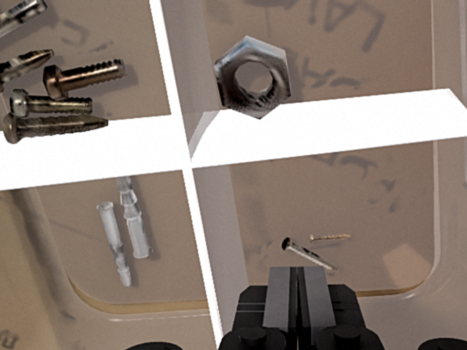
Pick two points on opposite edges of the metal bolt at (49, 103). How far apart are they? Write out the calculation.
Real span ≈ 3.0 cm
Opposite edges: (9, 103), (93, 103)
Span in pixels = 93 - 9 = 84 px
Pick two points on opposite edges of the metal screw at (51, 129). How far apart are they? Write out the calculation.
Real span ≈ 3.1 cm
Opposite edges: (2, 128), (90, 130)
Span in pixels = sqrt((90 - 2)^2 + (130 - 128)^2) = 88 px
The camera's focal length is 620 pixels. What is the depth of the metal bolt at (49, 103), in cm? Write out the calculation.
Distance from the camera = focal length * real span / span in pixels = 620 * 3.0 / 84 = 22.1 cm
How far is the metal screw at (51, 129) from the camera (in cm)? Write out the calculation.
Distance from the camera = focal length * real span / span in pixels = 620 * 3.1 / 88 = 21.8 cm
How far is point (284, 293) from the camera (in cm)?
13.7
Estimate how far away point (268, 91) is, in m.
0.225
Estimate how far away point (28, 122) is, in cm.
23.1
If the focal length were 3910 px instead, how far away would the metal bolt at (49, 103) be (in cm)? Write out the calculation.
Distance from the camera = focal length * real span / span in pixels = 3910 * 3.0 / 84 = 139.6 cm
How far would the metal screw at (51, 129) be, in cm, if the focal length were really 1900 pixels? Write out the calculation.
Distance from the camera = focal length * real span / span in pixels = 1900 * 3.1 / 88 = 66.9 cm
